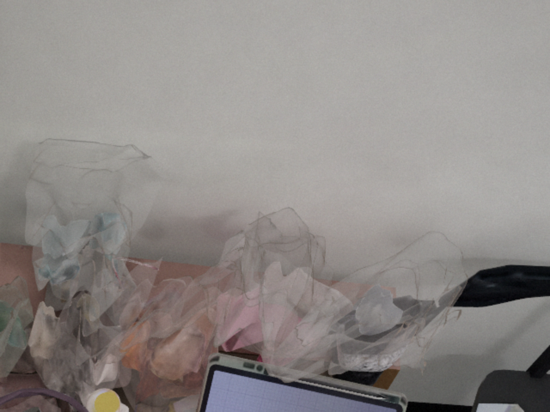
please estimate depth for the spot at pixel (226, 402)
I need it in centimetres.
Answer: 100.6 cm.
the spot at pixel (341, 409) further than 45 cm from cam
True or false?
Answer: True.
camera to the spot at pixel (317, 408) distance pls
I need it in centimetres.
Answer: 100.8 cm.
Estimate depth: the spot at pixel (396, 408). I need it in centimetres.
Answer: 100.9 cm.
